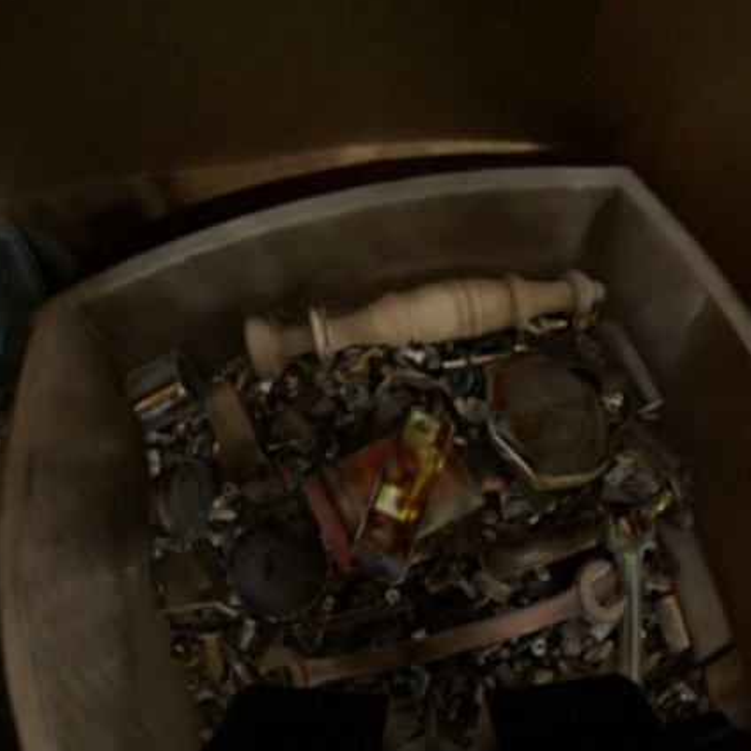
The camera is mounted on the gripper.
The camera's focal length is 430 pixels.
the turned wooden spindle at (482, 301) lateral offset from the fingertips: right by 0.024 m
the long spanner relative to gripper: left by 0.005 m, up by 0.027 m, forward by 0.026 m
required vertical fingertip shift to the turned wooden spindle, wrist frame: up by 0.159 m
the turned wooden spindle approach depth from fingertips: 0.080 m
